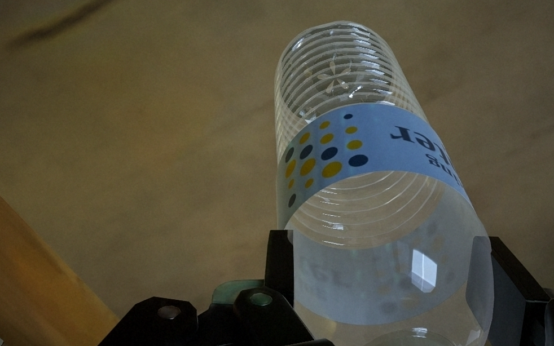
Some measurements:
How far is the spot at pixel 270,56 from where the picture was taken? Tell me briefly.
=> It's roughly 332 mm from the lens.
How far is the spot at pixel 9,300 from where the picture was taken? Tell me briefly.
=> It's roughly 1651 mm from the lens.
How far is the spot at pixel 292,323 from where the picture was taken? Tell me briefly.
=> It's roughly 112 mm from the lens.
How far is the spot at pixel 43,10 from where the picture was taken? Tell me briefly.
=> It's roughly 322 mm from the lens.
